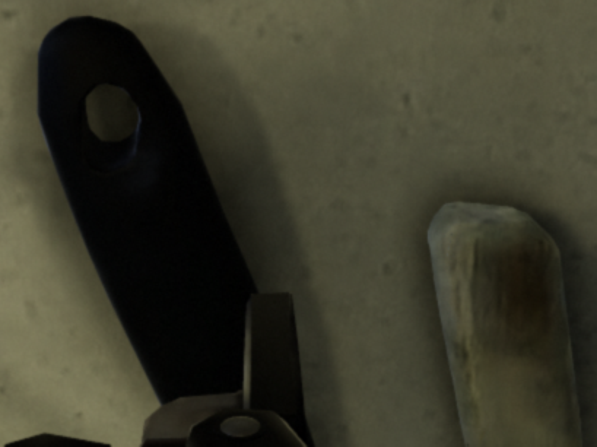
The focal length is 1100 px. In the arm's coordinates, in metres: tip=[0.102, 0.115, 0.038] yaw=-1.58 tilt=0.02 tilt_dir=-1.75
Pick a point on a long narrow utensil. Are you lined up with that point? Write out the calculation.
Long narrow utensil: pixel (532, 348)
Spot straight below the gripper: (387, 205)
Error right in the image ≈ 0.028 m
Error up in the image ≈ -0.028 m
Image right, in the arm's axes = (cos(yaw), sin(yaw)) = (cos(-1.58), sin(-1.58)) = (-0.009, -1.000)
Image up, in the arm's axes = (-sin(yaw), cos(yaw)) = (1.000, -0.009)
Move = error right · image right + error up · image up = 0.028 · (-0.009, -1.000) + (-0.028) · (1.000, -0.009) = (-0.028, -0.028) m
Target = tip + move = (0.102, 0.115) + (-0.028, -0.028) = (0.074, 0.087) m
Length of the move = √((-0.028)² + (-0.028)²) = 0.040 m
Lined up (within 0.02 m)? 0.040 ≥ 0.02, so no
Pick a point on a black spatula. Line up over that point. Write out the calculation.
Black spatula: pixel (126, 212)
Spot straight below the gripper: (387, 205)
Error right in the image ≈ -0.052 m
Error up in the image ≈ 0.009 m
Image right, in the arm's axes = (cos(yaw), sin(yaw)) = (cos(-1.58), sin(-1.58)) = (-0.009, -1.000)
Image up, in the arm's axes = (-sin(yaw), cos(yaw)) = (1.000, -0.009)
Move = error right · image right + error up · image up = -0.052 · (-0.009, -1.000) + 0.009 · (1.000, -0.009) = (0.009, 0.052) m
Target = tip + move = (0.102, 0.115) + (0.009, 0.052) = (0.111, 0.167) m
Length of the move = √(0.009² + 0.052²) = 0.053 m
Lined up before the move (within 0.02 m)? 0.053 ≥ 0.02, so no
